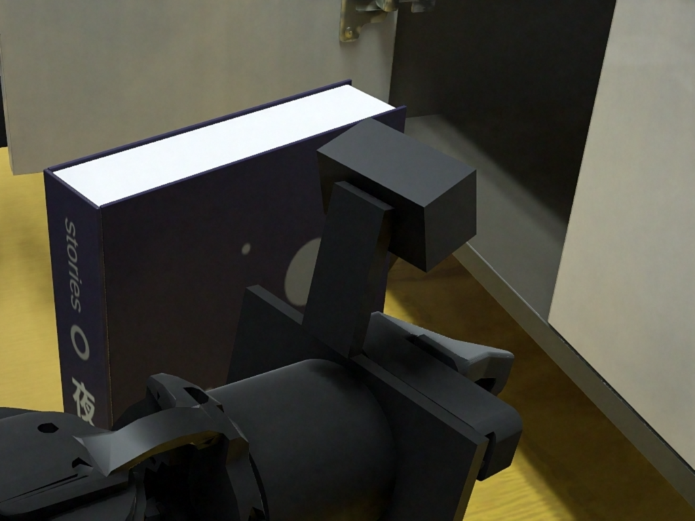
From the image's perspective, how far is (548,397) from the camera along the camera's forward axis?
29.06 inches

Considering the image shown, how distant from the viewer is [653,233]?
19.07 inches

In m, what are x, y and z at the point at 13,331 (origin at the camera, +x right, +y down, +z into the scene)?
(-0.238, 0.050, 0.756)

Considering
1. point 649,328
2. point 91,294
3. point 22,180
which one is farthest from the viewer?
point 22,180

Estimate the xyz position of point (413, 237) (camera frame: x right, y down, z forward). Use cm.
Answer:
(1.9, -0.6, 29.8)

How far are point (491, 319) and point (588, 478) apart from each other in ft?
0.57

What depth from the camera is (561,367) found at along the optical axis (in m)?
0.57

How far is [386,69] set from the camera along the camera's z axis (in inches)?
28.90

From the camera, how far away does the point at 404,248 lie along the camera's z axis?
30.4cm

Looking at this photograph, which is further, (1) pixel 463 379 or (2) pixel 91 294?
(2) pixel 91 294

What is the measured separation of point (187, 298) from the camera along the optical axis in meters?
0.43

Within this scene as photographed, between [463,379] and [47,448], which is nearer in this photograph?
[47,448]

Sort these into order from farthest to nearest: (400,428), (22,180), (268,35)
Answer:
(22,180) → (268,35) → (400,428)

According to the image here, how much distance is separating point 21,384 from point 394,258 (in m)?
0.29

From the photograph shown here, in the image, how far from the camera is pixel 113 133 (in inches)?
26.78

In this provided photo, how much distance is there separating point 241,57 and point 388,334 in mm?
376

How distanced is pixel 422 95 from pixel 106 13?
0.831 ft

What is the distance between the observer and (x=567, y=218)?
68.2cm

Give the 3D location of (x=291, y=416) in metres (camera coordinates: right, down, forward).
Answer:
(-0.016, 0.045, 0.306)

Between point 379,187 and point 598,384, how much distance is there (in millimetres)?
286

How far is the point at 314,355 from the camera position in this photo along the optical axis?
34.4 cm

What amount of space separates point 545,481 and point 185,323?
0.32 meters

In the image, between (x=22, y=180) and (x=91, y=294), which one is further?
(x=22, y=180)
